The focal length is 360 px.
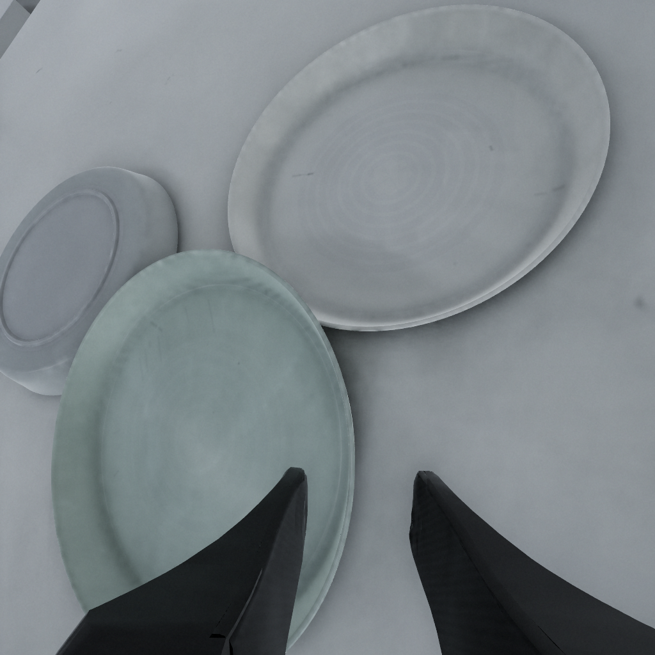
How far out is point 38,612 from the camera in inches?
8.04

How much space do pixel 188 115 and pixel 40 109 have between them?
248 mm

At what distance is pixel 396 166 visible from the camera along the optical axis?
0.195 meters

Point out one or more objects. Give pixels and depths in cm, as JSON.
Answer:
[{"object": "white round dish", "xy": [505, 127], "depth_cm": 17.8}]

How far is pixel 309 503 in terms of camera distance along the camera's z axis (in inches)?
5.80

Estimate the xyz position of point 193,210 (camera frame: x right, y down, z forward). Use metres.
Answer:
(-0.095, -0.083, 0.254)

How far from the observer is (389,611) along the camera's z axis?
0.463 feet

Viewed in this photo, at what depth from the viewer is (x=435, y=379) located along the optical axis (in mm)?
160

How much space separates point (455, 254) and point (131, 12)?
463mm

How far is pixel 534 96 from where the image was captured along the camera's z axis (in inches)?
6.97

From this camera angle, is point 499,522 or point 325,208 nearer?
point 499,522

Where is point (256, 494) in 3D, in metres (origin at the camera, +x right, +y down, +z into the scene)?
(-0.031, 0.074, 0.159)

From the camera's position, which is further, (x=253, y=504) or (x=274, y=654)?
(x=253, y=504)

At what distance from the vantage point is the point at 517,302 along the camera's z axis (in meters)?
0.156

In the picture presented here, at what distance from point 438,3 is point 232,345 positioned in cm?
24.6

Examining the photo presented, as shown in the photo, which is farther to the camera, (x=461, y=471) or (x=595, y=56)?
(x=595, y=56)

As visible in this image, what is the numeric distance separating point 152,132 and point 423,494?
34.3cm

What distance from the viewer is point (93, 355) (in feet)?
0.690
